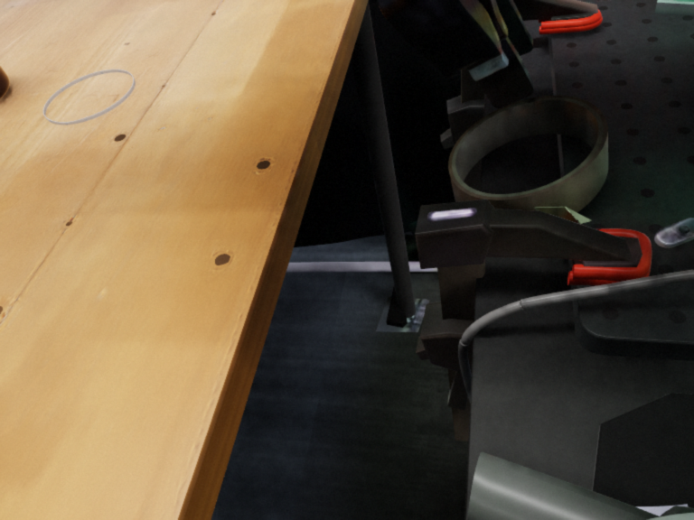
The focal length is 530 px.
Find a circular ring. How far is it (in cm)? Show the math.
Pixel: (563, 107)
Edges: (458, 139), (607, 165)
Size in the image = sqrt((607 - 458)**2 + (165 - 139)**2) = 151 px
True size ~ 8.2 cm
Depth = focal length * true size / size in the image = 530 * 8.2 / 151 = 28.8 cm
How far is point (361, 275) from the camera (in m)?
1.397
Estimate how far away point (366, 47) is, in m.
0.777
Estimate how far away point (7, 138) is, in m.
0.429
